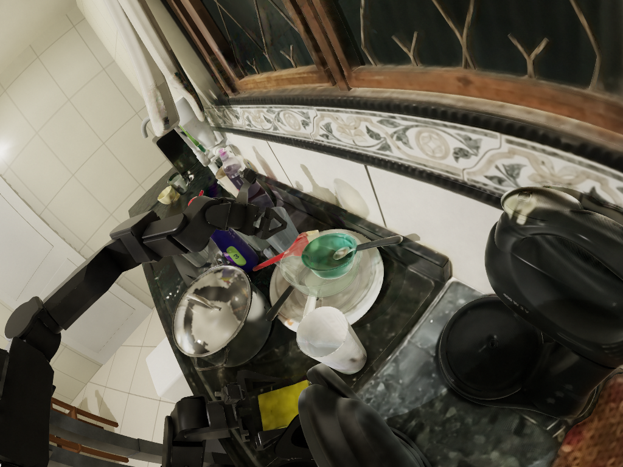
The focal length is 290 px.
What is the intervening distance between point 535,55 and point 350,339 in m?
0.436

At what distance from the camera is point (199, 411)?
41.5 cm

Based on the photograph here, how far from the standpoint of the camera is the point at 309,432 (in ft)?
0.327

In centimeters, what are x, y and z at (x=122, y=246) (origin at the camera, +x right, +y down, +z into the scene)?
(-46.8, 3.2, 62.3)

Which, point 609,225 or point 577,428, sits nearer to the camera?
point 609,225

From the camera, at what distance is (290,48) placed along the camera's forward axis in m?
0.434

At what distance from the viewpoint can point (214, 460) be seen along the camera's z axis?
0.796 meters

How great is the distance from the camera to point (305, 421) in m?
0.106

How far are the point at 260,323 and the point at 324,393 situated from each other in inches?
19.24

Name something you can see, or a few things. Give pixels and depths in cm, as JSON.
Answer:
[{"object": "white plastic cup", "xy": [349, 357], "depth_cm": 44.3}, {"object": "black stand mixer", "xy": [580, 253], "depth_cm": 19.2}, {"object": "green bowl", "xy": [324, 253], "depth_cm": 66.2}, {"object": "steel cookware", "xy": [200, 323], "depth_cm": 55.9}, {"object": "cooking pot", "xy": [235, 356], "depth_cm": 57.3}]

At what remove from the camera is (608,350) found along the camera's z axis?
15.8cm

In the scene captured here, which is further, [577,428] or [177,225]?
[177,225]

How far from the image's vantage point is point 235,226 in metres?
0.611

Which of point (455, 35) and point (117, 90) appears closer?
point (455, 35)

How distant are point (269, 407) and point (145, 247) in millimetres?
434

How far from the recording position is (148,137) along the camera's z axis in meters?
1.975

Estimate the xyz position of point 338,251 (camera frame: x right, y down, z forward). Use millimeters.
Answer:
(60, 40, 652)

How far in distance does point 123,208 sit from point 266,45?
2132mm
